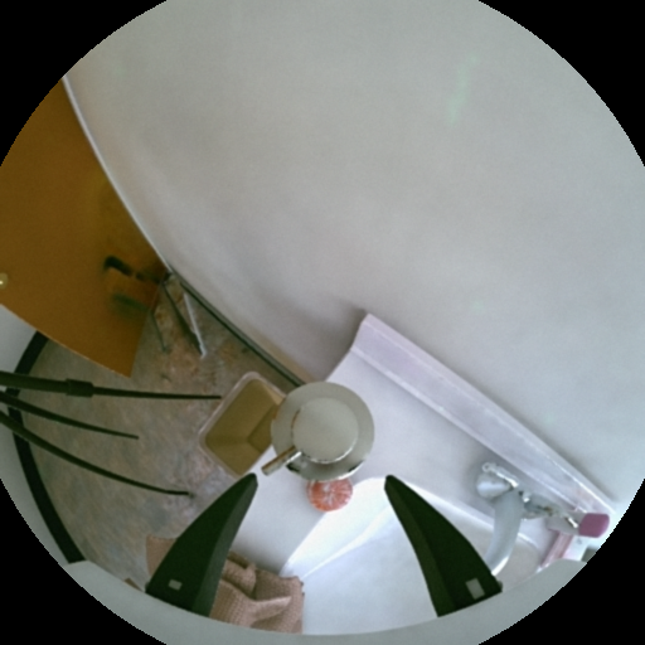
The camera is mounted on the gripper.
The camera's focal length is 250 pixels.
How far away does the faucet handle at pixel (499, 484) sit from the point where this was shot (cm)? 18.0 cm
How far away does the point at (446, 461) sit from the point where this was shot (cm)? 24.4 cm
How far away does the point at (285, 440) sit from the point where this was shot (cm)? 13.9 cm
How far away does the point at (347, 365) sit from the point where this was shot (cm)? 30.0 cm
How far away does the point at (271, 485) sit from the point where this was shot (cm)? 23.4 cm
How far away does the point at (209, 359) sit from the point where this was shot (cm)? 119.9 cm
